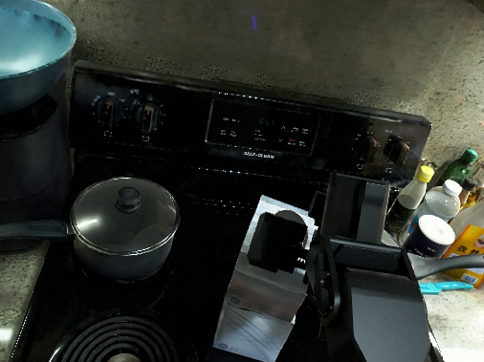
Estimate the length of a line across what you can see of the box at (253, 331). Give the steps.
Physical span ≈ 11.4 cm
Endpoints: (218, 323), (285, 340)
Span in the image = √((285 − 218)² + (340 − 323)²) = 69 px
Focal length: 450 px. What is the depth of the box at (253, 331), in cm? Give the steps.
Distance = focal length × physical span / span in the image = 450 × 11.4 / 69 = 74.3 cm
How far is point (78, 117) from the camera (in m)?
0.86
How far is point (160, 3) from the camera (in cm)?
87.9
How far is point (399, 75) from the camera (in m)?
1.03
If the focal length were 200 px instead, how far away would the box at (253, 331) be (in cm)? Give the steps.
Distance = focal length × physical span / span in the image = 200 × 11.4 / 69 = 33.0 cm
